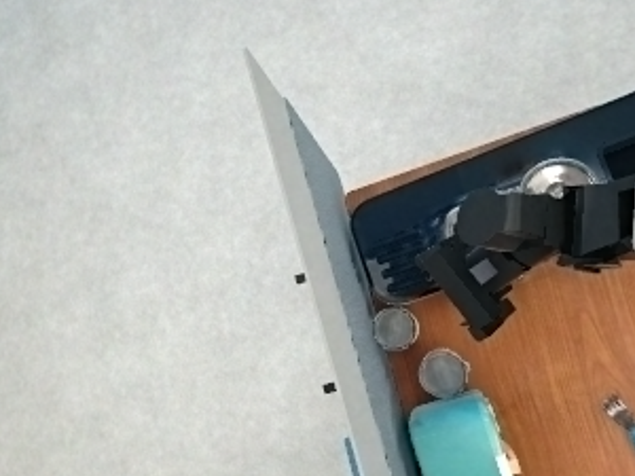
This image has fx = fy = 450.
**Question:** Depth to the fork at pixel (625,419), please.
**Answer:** ~58.5 cm

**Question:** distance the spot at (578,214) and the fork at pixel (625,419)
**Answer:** ~37.4 cm

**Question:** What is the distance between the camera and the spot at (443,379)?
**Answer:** ~59.8 cm

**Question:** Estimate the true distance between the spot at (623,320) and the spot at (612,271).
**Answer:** ~7.1 cm

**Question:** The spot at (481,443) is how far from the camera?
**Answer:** ~49.8 cm

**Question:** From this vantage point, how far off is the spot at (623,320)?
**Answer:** ~61.6 cm

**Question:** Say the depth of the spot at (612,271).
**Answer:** ~63.3 cm

